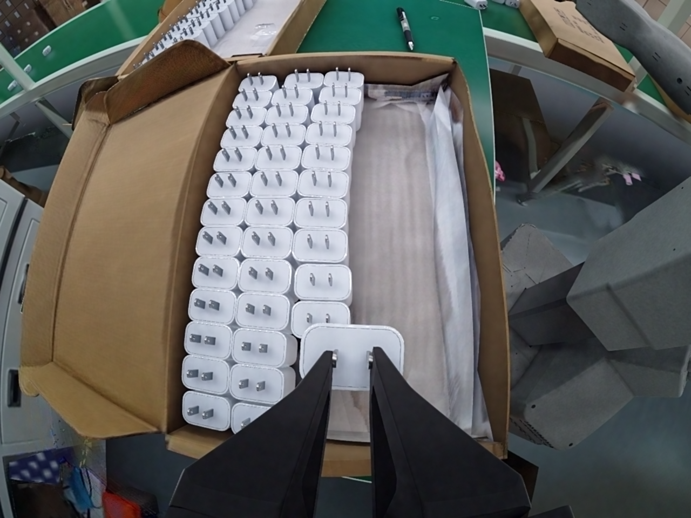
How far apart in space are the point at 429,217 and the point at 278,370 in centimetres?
19.0

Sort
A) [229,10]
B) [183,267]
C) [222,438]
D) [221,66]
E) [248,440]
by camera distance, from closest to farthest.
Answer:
[248,440]
[222,438]
[183,267]
[221,66]
[229,10]

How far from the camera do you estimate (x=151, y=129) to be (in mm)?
288

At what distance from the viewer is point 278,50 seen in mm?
317

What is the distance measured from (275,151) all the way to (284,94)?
0.233 feet

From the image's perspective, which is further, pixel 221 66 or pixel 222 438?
pixel 221 66

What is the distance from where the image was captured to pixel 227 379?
0.202 metres

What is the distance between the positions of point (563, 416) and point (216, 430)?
28.93 inches

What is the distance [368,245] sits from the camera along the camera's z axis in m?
0.274

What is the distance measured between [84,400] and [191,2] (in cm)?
64.1

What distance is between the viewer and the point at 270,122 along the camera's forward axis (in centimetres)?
27.0

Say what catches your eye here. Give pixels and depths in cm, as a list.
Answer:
- white charger plug [215,334]: 21.1 cm

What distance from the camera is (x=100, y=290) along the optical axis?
23.9cm

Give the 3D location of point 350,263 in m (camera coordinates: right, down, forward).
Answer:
(0.005, 0.004, 0.270)

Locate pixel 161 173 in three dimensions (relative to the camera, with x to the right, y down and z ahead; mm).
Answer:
(-179, -83, 253)

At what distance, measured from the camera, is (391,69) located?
0.291 metres

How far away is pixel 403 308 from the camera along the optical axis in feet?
0.841

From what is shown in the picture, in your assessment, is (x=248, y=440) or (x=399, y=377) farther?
(x=399, y=377)
